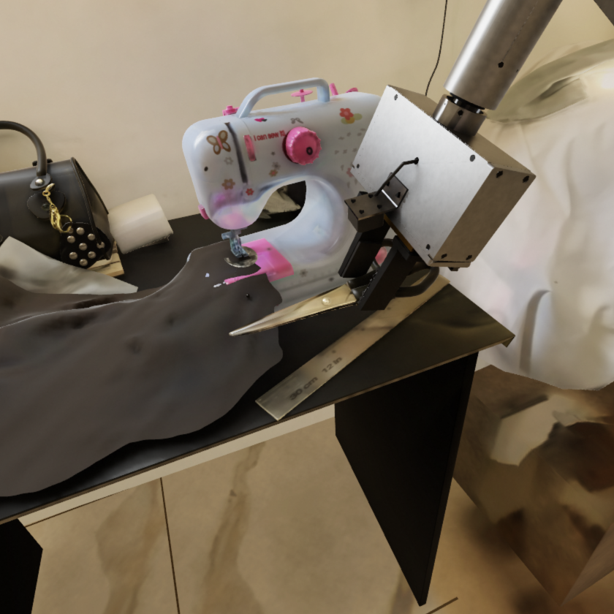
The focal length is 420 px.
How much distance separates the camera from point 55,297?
1.932ft

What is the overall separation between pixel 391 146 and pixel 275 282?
0.231 meters

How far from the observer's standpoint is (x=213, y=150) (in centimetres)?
42.6

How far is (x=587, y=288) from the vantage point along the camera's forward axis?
0.758 m

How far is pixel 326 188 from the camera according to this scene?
0.531 metres

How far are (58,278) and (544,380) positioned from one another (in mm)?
875

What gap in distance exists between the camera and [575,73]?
2.711ft

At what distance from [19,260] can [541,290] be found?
32.83 inches

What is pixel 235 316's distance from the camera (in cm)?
46.2

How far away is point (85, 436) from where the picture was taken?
15.53 inches

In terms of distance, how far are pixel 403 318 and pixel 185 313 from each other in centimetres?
26.9

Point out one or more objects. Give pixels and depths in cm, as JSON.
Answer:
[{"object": "ruler", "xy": [324, 371], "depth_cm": 47.0}, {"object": "black handled large scissors", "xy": [332, 300], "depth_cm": 41.6}, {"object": "dark gray fabric", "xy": [97, 390], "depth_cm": 43.2}]

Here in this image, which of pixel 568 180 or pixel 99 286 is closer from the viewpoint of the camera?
pixel 99 286

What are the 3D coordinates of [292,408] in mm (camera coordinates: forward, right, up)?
(432, -16, -103)

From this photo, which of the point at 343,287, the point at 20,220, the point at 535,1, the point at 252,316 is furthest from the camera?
the point at 20,220

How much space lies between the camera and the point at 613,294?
77.0cm

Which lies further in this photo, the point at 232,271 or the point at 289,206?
the point at 289,206

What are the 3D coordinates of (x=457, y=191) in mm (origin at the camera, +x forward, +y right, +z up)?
(287, 104, 80)
